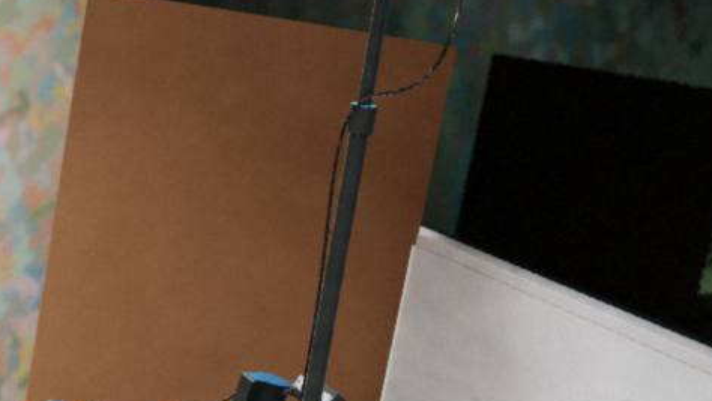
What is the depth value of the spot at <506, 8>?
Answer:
2.68 metres.
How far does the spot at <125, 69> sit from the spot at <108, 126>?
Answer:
0.10 metres.
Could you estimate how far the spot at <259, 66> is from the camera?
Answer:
2.46 metres.
